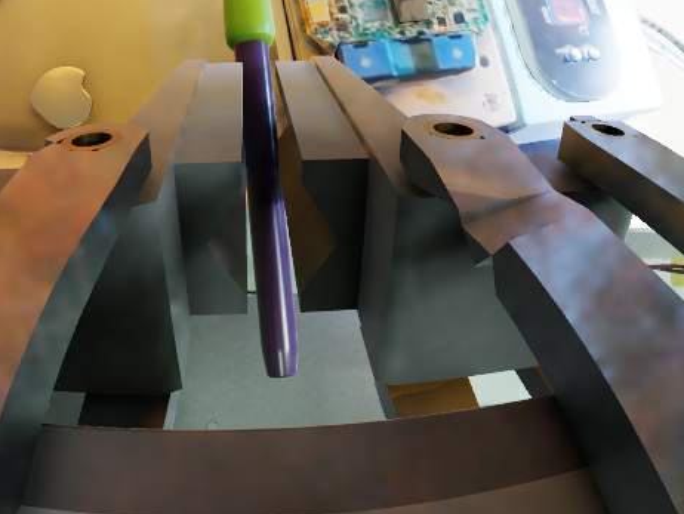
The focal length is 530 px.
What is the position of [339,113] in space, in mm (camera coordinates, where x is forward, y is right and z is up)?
(72, 0, 20)

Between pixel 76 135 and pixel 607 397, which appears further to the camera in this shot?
pixel 76 135

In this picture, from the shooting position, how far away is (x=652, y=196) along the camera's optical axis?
0.042 meters

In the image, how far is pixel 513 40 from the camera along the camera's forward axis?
0.580ft

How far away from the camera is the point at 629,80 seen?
188mm

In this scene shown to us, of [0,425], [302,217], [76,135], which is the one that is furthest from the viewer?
[302,217]

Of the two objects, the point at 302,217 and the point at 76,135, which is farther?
the point at 302,217

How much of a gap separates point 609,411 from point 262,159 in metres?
0.094

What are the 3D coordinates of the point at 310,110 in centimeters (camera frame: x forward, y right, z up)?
(7.3, -0.4, 2.1)

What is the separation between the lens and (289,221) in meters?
0.083

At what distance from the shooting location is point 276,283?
0.350ft

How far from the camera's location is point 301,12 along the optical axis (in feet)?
0.517

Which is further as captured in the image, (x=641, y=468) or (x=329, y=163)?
(x=329, y=163)

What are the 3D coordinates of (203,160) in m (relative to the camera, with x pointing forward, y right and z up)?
(0.056, -0.015, 0.010)

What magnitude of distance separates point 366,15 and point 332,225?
0.394ft

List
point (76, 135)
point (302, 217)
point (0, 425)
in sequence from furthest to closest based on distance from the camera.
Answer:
point (302, 217), point (76, 135), point (0, 425)

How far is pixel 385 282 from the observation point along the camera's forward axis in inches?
2.13

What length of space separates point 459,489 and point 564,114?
0.186 m

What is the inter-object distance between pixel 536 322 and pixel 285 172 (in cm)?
7.4

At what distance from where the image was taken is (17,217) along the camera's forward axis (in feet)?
0.102

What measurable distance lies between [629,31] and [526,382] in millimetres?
192

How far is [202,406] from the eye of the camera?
0.542 metres

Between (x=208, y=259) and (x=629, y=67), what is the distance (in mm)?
201
